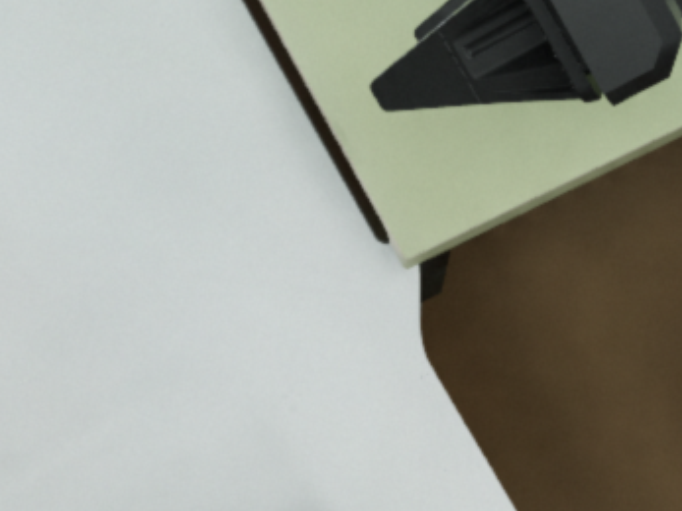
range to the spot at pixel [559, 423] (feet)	4.6
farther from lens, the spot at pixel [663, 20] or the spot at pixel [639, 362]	spot at pixel [639, 362]
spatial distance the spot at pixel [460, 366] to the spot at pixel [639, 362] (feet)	0.6
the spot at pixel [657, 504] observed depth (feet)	4.5
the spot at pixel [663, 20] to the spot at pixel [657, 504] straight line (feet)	3.5
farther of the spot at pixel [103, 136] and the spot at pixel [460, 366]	spot at pixel [460, 366]
